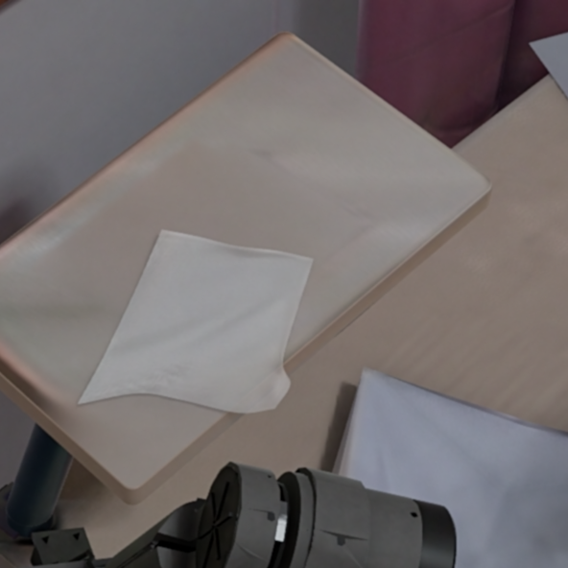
camera depth of the white cloth ... 2.07 m
the white cloth aperture needed ... 0.09 m
